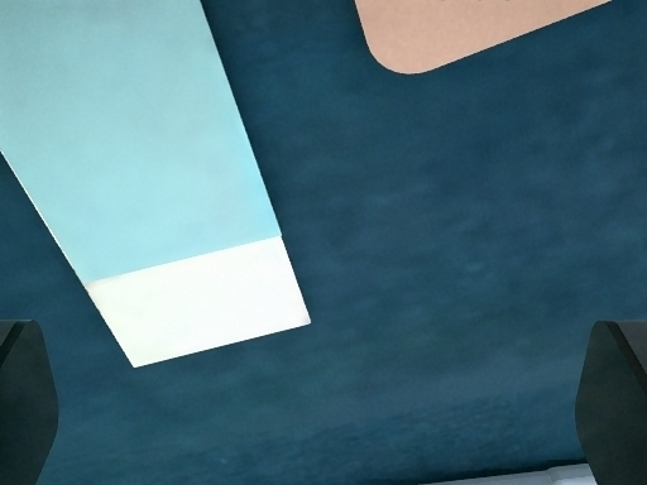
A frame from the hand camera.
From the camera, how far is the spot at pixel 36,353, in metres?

0.107

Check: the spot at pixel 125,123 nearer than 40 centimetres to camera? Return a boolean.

True

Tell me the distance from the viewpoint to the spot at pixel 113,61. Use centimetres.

19.7

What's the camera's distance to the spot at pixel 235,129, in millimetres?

214

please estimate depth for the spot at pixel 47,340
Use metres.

0.255

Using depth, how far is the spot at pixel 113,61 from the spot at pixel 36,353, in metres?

0.111

